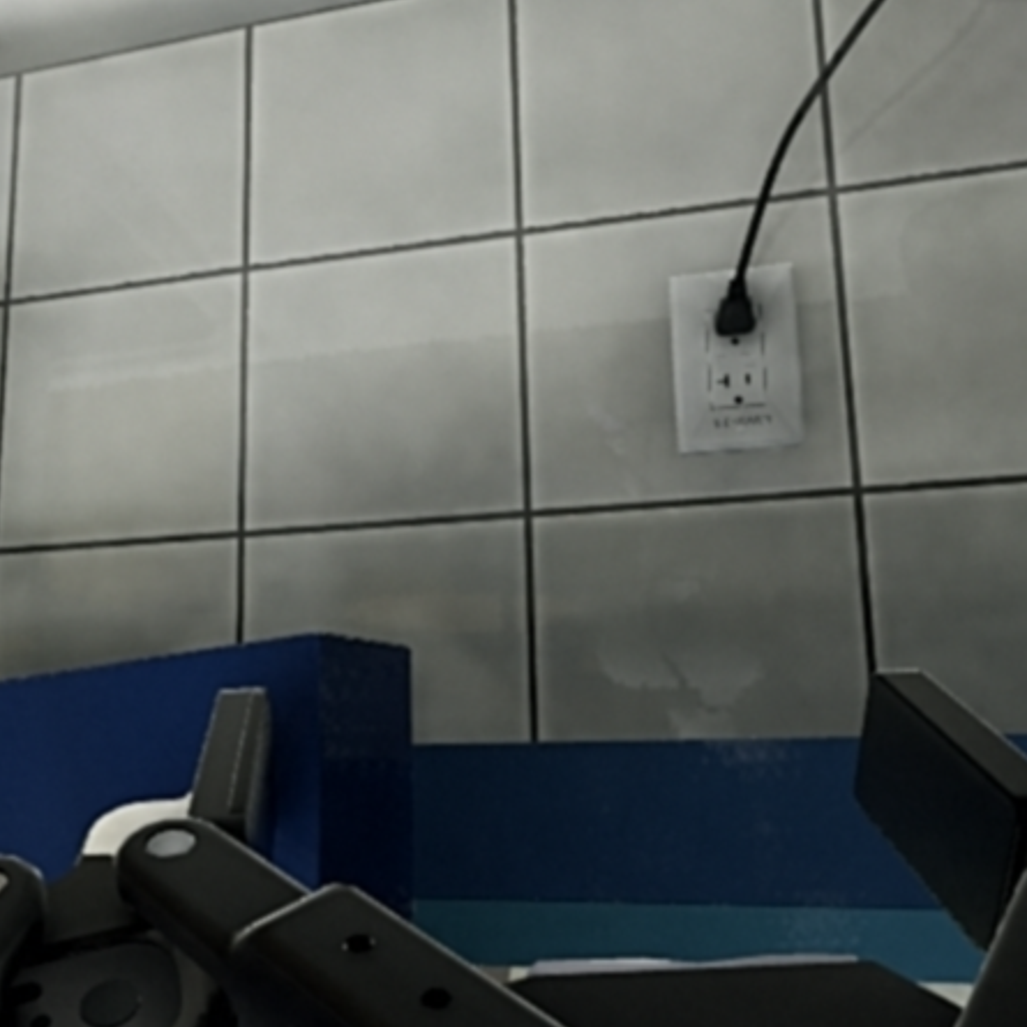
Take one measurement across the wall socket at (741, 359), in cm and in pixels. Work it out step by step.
Real span: about 7.5 cm
Edges: (673, 364), (798, 355)
Apparent span = sqrt((798 - 673)^2 + (364 - 355)^2) = 125 px
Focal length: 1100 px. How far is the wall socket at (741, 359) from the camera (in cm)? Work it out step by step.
Distance = focal length * real span / apparent span = 1100 * 7.5 / 125 = 66.0 cm
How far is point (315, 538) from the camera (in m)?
0.763
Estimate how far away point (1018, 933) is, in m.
0.090
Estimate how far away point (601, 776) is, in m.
0.355
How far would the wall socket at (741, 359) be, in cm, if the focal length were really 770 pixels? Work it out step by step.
Distance = focal length * real span / apparent span = 770 * 7.5 / 125 = 46.2 cm
